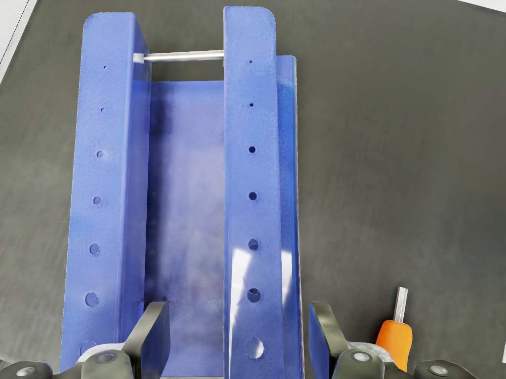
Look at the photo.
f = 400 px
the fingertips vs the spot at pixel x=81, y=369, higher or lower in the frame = higher
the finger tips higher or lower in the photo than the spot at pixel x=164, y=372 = higher
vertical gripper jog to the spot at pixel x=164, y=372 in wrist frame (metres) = down by 0.069
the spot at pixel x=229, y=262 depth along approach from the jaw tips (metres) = 0.018
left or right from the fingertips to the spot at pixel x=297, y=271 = right
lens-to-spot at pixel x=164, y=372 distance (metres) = 0.242
